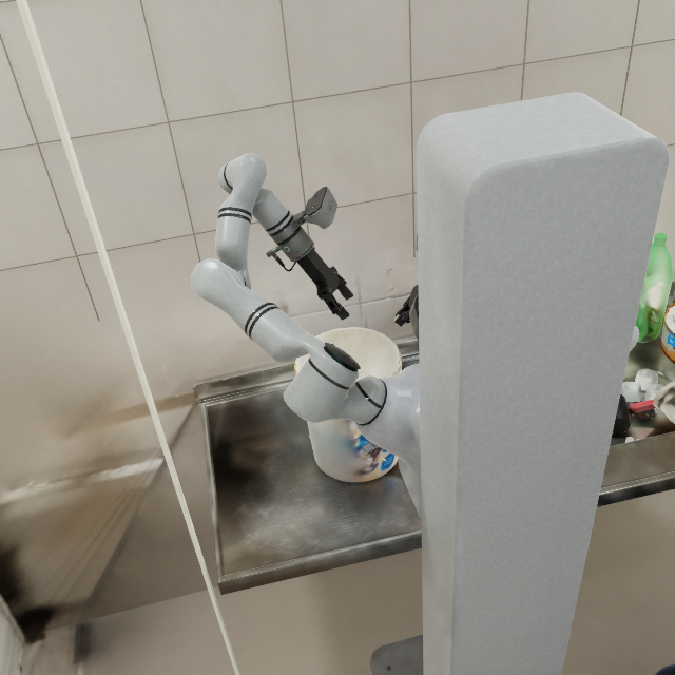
Q: checking depth order, the orange tub at x=666, y=339 or the surface at x=564, y=220 nearer the camera?
A: the surface at x=564, y=220
Q: Along the viewing direction, how far away is the surface at x=551, y=424? Measure in centimeters.
A: 93.0 centimeters
Q: Tell me how far into the scene the surface at x=449, y=634 sits, measured from the camera. Measure in centimeters.
A: 119.3 centimeters
Q: How far into the scene is the surface at x=501, y=229, counting from the camera? Measure in centimeters.
A: 73.5 centimeters
